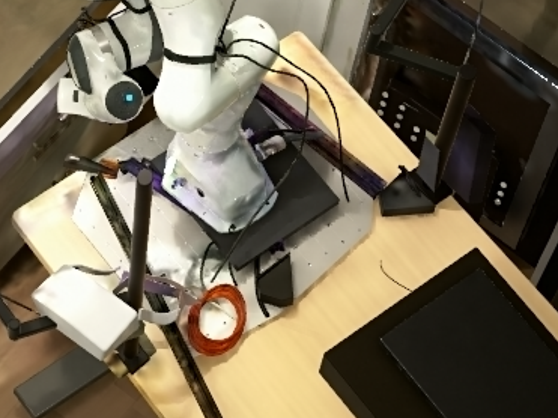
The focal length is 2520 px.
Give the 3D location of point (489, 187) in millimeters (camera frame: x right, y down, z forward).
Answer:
(438, -45, 5264)

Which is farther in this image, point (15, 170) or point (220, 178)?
point (15, 170)

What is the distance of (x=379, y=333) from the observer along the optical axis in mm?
4467

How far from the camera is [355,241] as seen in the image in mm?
4628

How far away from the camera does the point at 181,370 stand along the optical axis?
4496mm

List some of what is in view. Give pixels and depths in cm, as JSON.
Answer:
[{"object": "black rectangular slab", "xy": [474, 379], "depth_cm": 442.6}, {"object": "white rounded box", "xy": [112, 322], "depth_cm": 418.2}]

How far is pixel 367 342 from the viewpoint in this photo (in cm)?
445.7

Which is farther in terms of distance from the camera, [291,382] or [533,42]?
[533,42]

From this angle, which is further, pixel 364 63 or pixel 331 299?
pixel 364 63

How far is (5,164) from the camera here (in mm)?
4753

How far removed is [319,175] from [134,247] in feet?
2.267

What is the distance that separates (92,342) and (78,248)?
43.3 centimetres

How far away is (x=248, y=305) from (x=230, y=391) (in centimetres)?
16.6

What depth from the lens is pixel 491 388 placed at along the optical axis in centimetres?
442.2

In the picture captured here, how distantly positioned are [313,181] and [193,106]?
44.7cm

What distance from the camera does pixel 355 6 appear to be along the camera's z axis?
5167 millimetres

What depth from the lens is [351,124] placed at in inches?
186.70

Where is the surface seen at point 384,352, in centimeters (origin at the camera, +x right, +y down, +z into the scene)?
(18.5, 25.3, 445.2)
